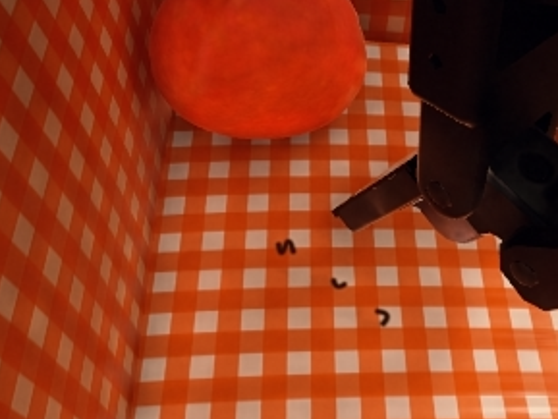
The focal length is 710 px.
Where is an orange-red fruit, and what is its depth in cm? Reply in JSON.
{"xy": [232, 16], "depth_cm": 15.4}
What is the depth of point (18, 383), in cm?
10.2
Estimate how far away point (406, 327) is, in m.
0.16
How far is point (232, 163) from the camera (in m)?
0.19
